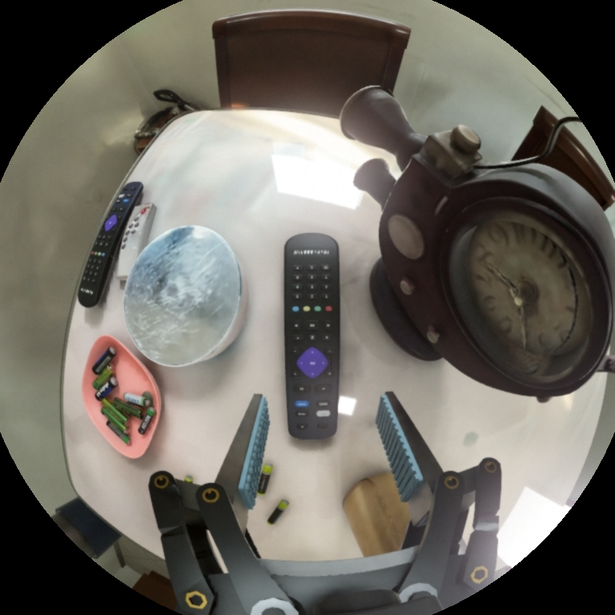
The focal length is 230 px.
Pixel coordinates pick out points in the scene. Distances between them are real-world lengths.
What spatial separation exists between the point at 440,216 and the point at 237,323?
0.588 feet

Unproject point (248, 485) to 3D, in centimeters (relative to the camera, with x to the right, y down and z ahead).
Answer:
(-2.2, 6.8, 6.7)

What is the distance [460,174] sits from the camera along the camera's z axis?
8.1 centimetres

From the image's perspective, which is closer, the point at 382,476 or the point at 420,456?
the point at 420,456

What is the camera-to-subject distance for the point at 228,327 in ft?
0.61

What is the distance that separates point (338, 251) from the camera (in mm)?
212

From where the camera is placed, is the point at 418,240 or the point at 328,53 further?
the point at 328,53

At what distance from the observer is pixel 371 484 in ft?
0.60

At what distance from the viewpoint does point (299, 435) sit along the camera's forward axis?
0.631ft

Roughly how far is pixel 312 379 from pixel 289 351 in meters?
0.03

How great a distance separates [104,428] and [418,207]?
40.4cm

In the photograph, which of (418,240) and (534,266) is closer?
(534,266)

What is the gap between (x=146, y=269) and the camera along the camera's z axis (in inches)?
7.68

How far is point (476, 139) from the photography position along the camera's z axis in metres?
0.06

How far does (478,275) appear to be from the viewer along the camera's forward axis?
0.359 ft

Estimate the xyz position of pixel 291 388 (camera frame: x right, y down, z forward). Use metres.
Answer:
(-0.015, 0.073, 0.197)

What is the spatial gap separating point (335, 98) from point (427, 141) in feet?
1.55
